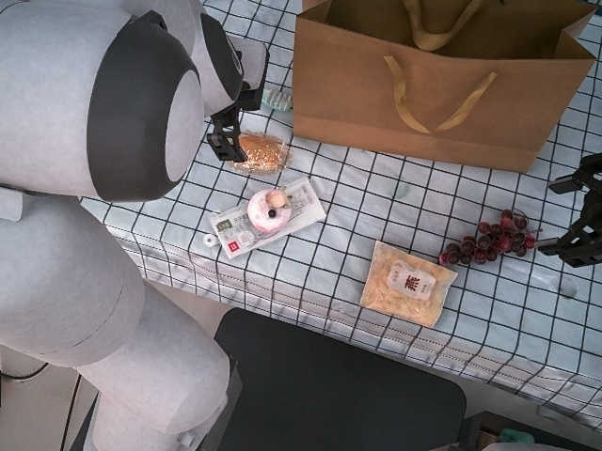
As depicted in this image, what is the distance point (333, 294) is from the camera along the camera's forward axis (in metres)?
1.046

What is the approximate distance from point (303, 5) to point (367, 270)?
420mm

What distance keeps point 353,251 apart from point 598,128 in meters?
0.497

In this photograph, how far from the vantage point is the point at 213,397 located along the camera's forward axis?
0.629 metres

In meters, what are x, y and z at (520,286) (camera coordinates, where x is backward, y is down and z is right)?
(-1.059, 0.096, 0.348)

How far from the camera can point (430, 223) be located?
3.591 ft

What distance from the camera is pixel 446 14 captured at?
1.000m

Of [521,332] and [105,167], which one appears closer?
[105,167]

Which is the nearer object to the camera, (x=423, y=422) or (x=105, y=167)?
(x=105, y=167)

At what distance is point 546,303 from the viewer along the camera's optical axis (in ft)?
3.437

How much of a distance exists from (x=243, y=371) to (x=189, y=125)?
1234 millimetres

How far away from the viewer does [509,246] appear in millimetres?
1044

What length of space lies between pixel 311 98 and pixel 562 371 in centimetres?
57.1

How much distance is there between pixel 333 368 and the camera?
61.20 inches

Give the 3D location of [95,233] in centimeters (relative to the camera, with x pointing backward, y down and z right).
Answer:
(-44.6, 0.5, -13.7)

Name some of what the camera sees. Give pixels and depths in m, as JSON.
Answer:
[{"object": "pink cupcake", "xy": [265, 218], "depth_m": 1.035}, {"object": "green brush", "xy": [270, 100], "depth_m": 1.163}, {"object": "snack bag", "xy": [415, 284], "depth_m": 1.023}]

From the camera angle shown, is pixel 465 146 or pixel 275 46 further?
pixel 275 46

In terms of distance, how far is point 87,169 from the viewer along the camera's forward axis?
1.199ft
